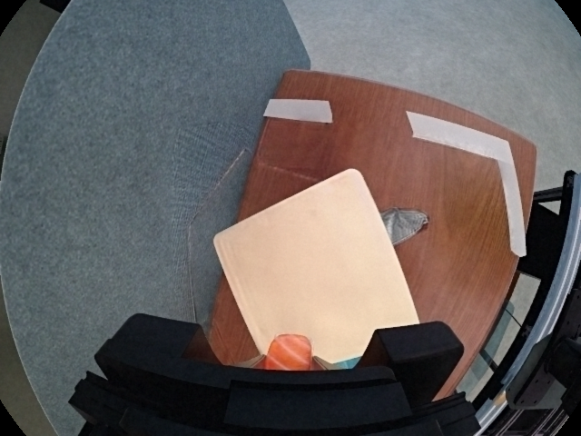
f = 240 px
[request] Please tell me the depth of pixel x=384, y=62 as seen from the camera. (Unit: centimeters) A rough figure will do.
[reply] 87 cm.
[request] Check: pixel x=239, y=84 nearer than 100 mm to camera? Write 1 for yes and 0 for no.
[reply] 0
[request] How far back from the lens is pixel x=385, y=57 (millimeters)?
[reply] 864 mm.
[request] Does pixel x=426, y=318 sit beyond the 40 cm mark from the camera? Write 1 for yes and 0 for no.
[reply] 0
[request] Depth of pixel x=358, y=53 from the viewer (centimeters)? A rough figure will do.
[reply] 90 cm.
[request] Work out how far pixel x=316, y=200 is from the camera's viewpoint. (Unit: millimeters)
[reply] 185 mm.
